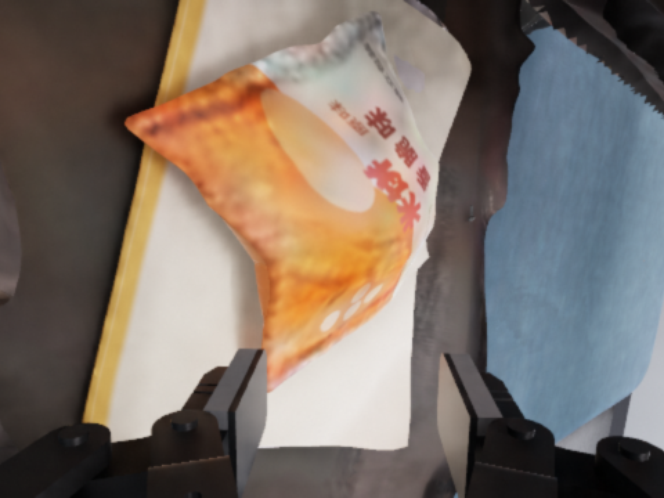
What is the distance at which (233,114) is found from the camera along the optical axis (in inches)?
7.38

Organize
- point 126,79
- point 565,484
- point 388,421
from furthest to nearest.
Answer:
point 388,421
point 126,79
point 565,484

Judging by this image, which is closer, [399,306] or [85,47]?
[85,47]

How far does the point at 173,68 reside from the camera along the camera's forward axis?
19.1 centimetres

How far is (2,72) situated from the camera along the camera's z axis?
0.159 m

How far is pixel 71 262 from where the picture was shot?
0.594ft

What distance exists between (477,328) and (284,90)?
0.200 meters

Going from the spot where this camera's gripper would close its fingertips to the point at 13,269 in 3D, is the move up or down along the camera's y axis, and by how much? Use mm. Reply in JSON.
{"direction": "up", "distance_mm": 33}

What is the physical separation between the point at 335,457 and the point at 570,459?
200mm

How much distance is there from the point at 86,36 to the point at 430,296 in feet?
0.713

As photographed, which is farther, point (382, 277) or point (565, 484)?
point (382, 277)

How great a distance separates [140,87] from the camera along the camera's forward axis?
0.190m

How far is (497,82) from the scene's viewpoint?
0.330 metres

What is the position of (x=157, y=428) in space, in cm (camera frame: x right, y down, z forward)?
(-3.2, 3.3, 10.8)

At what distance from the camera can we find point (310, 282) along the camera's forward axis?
210mm

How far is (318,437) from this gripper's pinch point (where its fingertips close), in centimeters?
11.3

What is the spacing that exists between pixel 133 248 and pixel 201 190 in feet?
0.096

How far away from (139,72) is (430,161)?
115 mm

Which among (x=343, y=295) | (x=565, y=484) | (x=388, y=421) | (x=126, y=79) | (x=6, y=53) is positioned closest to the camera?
(x=565, y=484)

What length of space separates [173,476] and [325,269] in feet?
0.425

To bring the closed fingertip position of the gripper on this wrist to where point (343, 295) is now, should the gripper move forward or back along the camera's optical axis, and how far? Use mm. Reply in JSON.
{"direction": "forward", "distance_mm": 70}

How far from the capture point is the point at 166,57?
0.190m

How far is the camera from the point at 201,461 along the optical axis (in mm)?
89

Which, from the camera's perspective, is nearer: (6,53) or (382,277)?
(6,53)

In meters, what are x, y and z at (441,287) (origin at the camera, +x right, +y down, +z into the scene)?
(0.063, 0.022, 0.332)

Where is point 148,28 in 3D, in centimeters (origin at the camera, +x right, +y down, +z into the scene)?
(-5.9, -7.1, 18.9)

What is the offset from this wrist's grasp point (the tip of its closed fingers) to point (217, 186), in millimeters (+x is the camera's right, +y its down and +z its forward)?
(-42, -57, 39)
